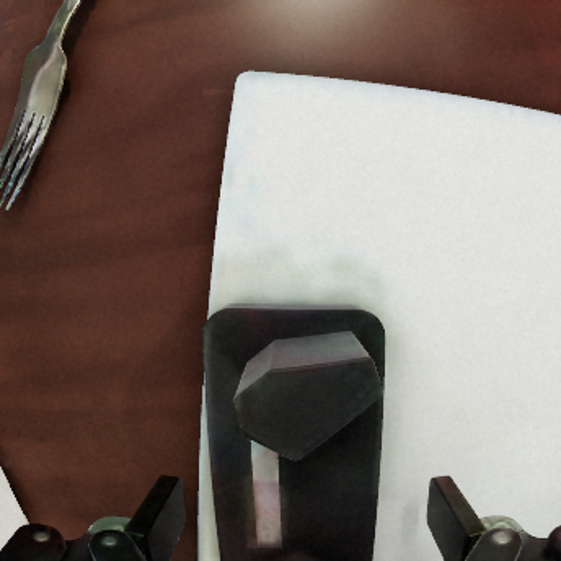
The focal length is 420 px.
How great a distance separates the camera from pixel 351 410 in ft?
0.343

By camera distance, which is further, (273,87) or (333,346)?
(273,87)

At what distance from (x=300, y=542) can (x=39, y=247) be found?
16.1 centimetres

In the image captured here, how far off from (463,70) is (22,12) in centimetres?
22.0

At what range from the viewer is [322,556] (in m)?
0.146

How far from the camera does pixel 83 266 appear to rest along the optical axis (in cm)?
16.1

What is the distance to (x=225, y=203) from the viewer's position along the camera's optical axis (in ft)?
0.490

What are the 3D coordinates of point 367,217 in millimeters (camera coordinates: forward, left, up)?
(148, -32, 22)

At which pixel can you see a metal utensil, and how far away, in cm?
(44, 74), 14.8 cm

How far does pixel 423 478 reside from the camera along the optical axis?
15.6cm

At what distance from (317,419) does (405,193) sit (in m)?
0.088

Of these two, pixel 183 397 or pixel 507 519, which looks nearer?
pixel 507 519

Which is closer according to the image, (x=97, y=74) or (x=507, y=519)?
(x=507, y=519)

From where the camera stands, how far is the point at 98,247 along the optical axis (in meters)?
0.160

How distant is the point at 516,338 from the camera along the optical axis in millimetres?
150

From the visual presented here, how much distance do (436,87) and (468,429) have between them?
143 millimetres

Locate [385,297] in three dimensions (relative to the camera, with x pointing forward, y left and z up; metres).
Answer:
(0.150, -0.038, -0.007)

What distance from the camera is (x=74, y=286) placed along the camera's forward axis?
0.162 metres
